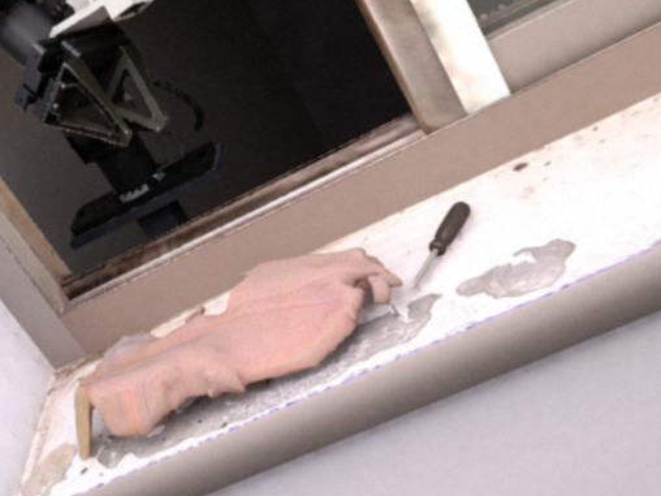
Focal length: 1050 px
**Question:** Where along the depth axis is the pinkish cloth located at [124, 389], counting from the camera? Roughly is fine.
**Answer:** 78 cm

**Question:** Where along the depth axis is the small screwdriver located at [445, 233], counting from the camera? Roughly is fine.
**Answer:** 83 cm

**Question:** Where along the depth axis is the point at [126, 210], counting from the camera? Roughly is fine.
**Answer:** 126 cm

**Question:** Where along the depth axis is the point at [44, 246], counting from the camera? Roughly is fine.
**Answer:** 100 cm

